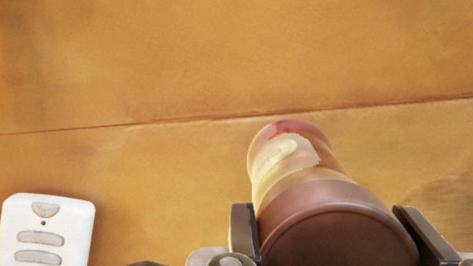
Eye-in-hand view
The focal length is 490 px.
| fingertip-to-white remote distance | 7.2 inches |
